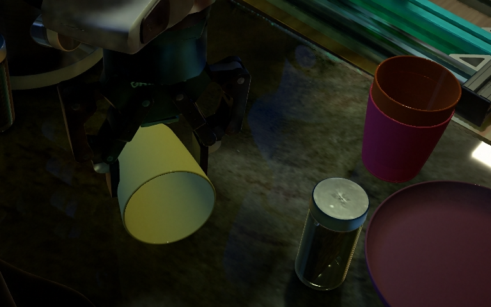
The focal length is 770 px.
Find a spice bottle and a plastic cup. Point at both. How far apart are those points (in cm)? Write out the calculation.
Spice bottle: at (318, 266), depth ≈ 60.9 cm
Plastic cup: at (412, 95), depth ≈ 72.2 cm
Gap across the image ≈ 17.4 cm
Depth gap = 72.2 - 60.9 = 11.3 cm
Straight-line distance = √(gap across the image² + depth gap²) = √(17.4² + 11.3²) = 20.7 cm
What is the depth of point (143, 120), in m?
0.578
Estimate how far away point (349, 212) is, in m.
0.572
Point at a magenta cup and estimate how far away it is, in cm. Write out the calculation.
Position in the image: (410, 149)
Opposite edges: (364, 126), (433, 150)
Size in the image = √((433 - 364)² + (150 - 126)²) = 73 px
Real size ≈ 6.5 cm
Depth = focal length · real size / size in the image = 770 · 6.5 / 73 = 68.6 cm
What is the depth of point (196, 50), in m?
0.528
